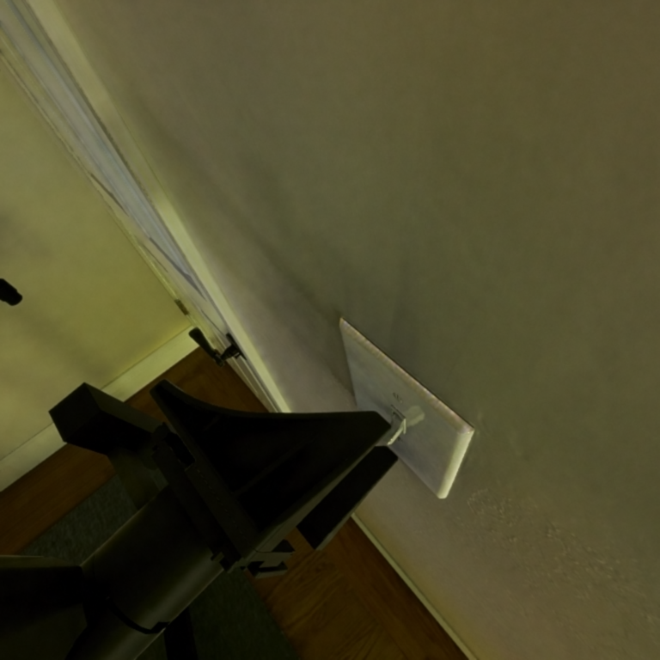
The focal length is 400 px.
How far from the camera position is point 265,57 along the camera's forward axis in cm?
11.3

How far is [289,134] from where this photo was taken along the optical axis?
5.10 inches

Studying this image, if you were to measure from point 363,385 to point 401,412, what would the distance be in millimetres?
29

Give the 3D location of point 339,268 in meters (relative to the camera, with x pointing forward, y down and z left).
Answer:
(0.166, -0.025, -0.004)

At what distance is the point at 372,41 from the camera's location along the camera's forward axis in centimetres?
8.1

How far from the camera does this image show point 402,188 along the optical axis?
0.103 metres

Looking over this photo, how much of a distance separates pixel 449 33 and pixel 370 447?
0.164 m

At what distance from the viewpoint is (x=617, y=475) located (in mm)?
108

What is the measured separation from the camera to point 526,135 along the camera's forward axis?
0.069 meters

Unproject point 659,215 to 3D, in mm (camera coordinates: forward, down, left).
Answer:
(61, -17, -50)

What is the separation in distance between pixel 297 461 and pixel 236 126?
15.0cm

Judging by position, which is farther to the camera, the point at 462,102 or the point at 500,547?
the point at 500,547

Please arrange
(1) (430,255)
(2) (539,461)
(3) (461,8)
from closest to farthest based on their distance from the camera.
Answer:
(3) (461,8) < (1) (430,255) < (2) (539,461)

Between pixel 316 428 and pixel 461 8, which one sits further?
pixel 316 428

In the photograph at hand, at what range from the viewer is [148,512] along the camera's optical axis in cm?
21.5

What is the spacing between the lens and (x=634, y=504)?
111mm

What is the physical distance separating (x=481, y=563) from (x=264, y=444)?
8.42 inches
